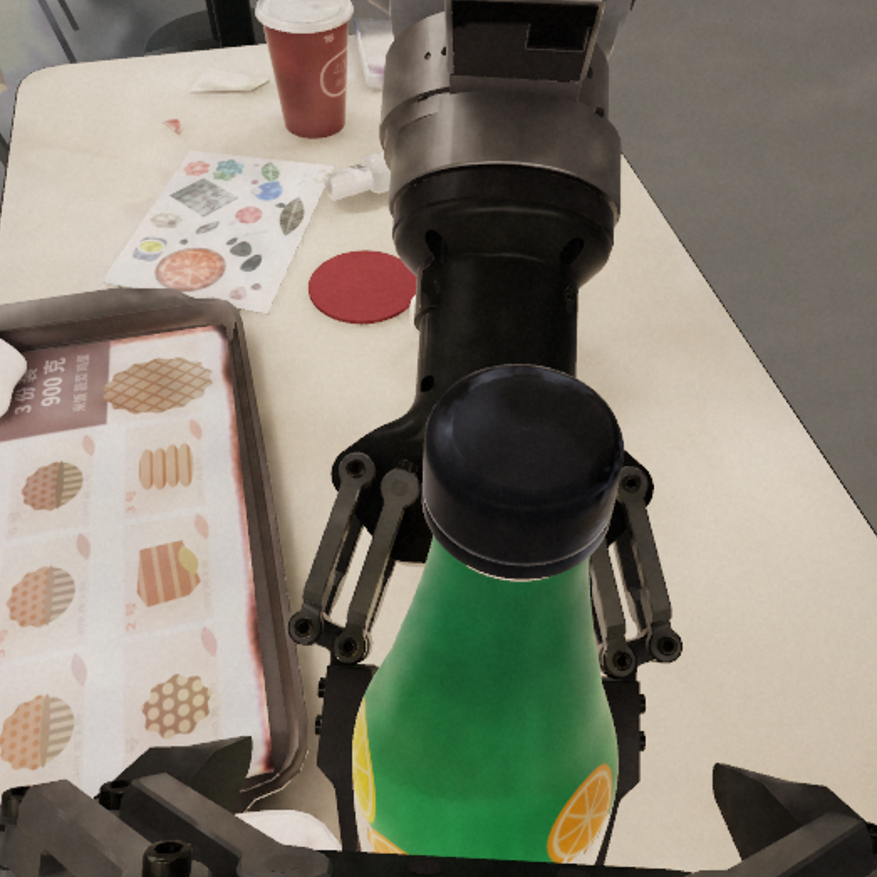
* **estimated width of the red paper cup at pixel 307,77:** 6.9 cm.
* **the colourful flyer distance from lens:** 80.4 cm.
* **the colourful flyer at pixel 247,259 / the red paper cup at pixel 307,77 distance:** 20.4 cm.
